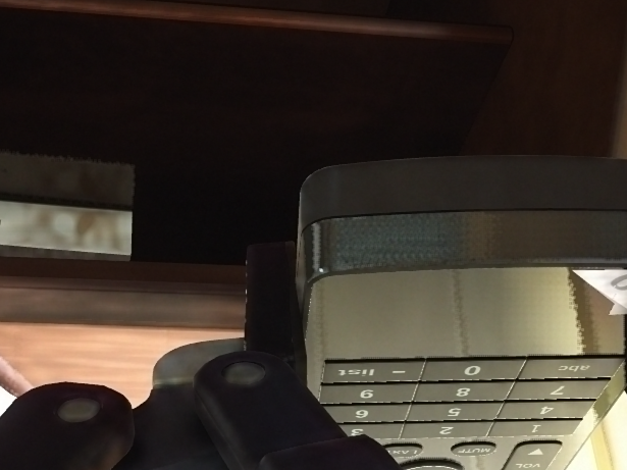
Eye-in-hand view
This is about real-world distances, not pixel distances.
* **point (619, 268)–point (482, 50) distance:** 25.9 centimeters
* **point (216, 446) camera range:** 11.6 centimeters
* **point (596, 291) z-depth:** 13.8 centimeters
